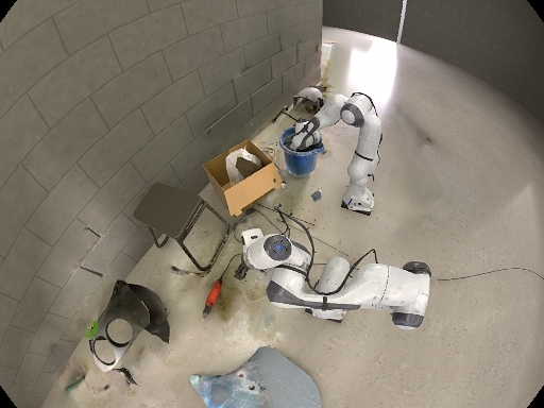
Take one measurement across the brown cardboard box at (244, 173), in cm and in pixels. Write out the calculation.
True size: about 40.1 cm
Edge pixels: (216, 193), (268, 158)
Apparent size = sqrt((268 - 216)^2 + (193 - 158)^2) = 63 px
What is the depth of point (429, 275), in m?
0.55
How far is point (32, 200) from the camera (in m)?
0.56
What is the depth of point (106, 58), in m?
0.61
